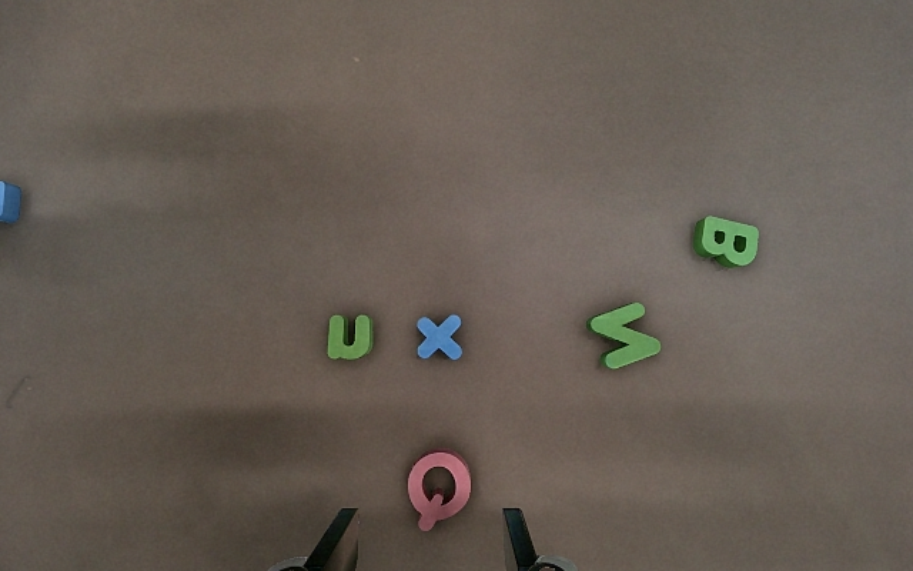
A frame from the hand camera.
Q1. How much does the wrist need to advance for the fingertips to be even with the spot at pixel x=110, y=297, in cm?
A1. 5 centimeters.

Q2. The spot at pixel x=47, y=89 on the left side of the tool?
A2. Yep

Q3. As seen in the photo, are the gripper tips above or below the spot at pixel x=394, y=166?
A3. The gripper tips appear below the spot at pixel x=394, y=166 in the photo.

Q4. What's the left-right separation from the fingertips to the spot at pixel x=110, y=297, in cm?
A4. For the spot at pixel x=110, y=297: 20 centimeters left.

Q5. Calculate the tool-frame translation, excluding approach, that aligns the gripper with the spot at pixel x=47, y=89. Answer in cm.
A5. Move the gripper 26 centimeters left and 24 centimeters up.

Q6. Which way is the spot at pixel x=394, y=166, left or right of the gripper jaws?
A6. I'd say left.

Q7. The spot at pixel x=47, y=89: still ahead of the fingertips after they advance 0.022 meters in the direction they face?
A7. Yep

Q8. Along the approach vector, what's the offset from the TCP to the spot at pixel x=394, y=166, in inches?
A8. 2 inches forward.

